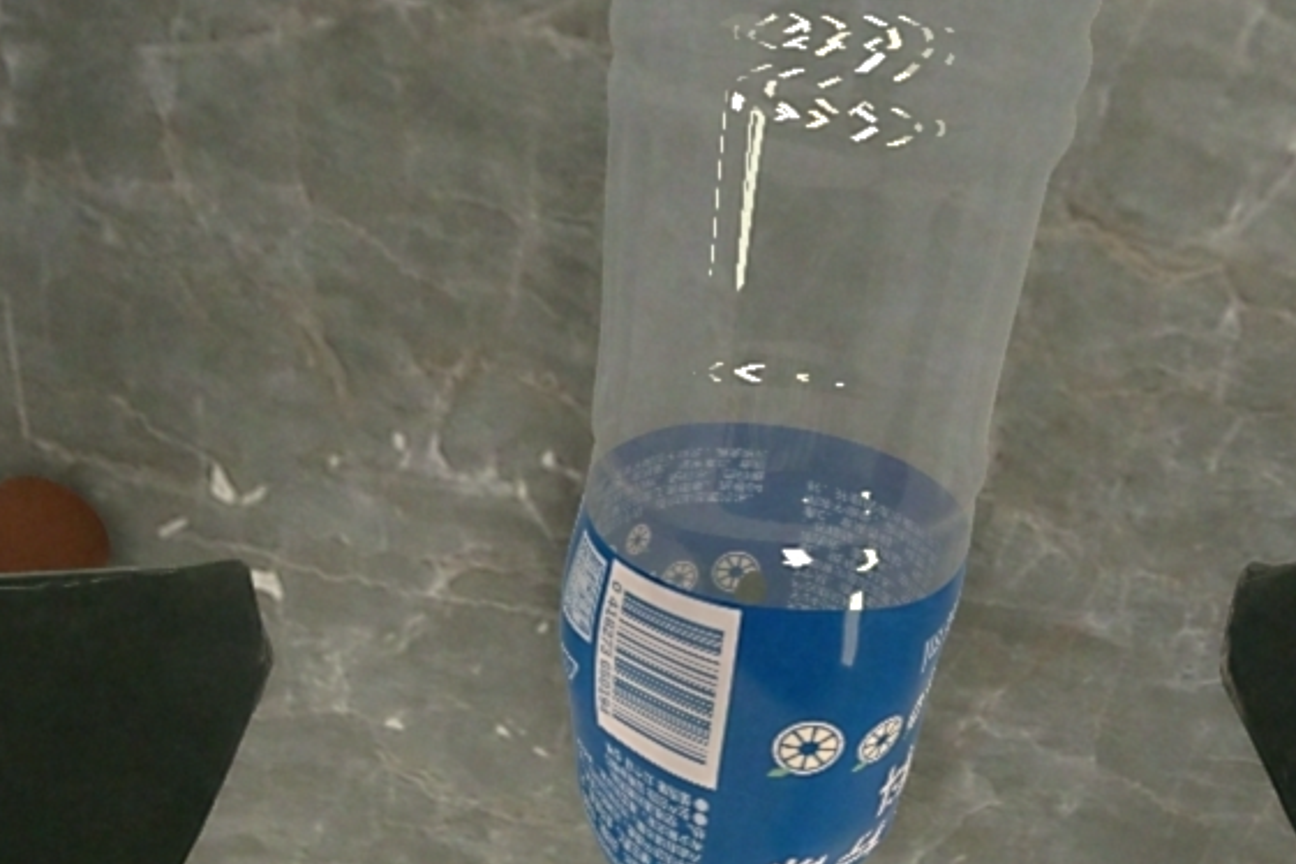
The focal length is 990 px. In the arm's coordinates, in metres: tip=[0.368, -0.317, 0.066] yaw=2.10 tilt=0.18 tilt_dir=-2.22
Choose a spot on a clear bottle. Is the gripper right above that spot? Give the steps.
Clear bottle: pixel (731, 567)
Spot straight below the gripper: (753, 344)
Error right in the picture ≈ -0.003 m
Error up in the picture ≈ -0.034 m
Picture right, in the arm's axes = (cos(yaw), sin(yaw)) = (cos(2.10), sin(2.10)) = (-0.505, 0.863)
Picture up, in the arm's axes = (-sin(yaw), cos(yaw)) = (-0.863, -0.505)
Move = error right × picture right + error up × picture up = -0.003 × (-0.505, 0.863) + (-0.034) × (-0.863, -0.505) = (0.031, 0.015) m
Target = tip + move = (0.368, -0.317) + (0.031, 0.015) = (0.399, -0.302) m
Length of the move = √(0.031² + 0.015²) = 0.034 m
Lined up (within 0.02 m)? 0.034 ≥ 0.02, so no
